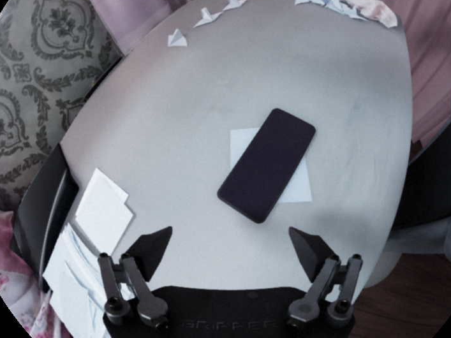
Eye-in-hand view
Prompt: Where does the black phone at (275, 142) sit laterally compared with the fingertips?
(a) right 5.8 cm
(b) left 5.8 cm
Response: (a) right 5.8 cm

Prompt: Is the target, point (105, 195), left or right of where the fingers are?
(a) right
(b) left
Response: (b) left

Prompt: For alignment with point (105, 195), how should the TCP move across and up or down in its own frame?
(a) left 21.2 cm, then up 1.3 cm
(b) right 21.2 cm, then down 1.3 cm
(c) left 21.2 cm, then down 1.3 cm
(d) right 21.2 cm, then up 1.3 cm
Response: (c) left 21.2 cm, then down 1.3 cm

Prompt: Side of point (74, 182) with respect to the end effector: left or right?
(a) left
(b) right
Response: (a) left

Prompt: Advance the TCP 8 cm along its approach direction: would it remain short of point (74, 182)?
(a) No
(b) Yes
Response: (b) Yes

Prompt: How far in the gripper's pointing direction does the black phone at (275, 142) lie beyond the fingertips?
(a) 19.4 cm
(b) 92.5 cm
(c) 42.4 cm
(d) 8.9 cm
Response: (d) 8.9 cm

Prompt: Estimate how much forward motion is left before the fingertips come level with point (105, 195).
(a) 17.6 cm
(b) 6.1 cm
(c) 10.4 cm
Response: (c) 10.4 cm

